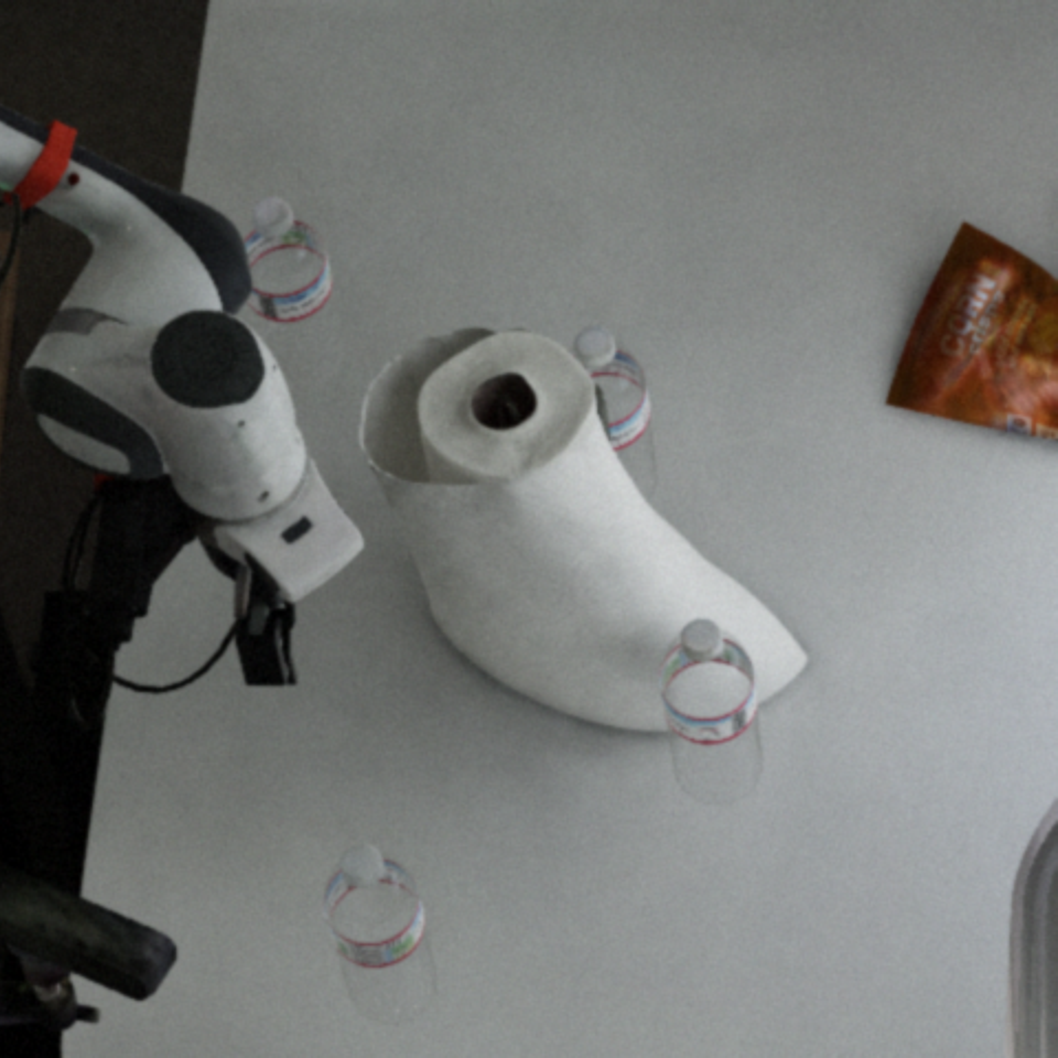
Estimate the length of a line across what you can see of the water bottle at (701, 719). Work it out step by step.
True size ≈ 6.2 cm
Opposite edges: (667, 723), (757, 714)
Size in pixels = √((757 - 667)² + (723 - 714)²) = 90 px
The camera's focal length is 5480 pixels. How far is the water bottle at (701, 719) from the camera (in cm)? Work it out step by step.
Depth = focal length × true size / size in pixels = 5480 × 6.2 / 90 = 377.5 cm
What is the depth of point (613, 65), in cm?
416.4
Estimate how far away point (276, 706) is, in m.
3.923
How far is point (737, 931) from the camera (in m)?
3.782
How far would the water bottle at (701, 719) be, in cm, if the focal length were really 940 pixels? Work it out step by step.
Depth = focal length × true size / size in pixels = 940 × 6.2 / 90 = 64.8 cm
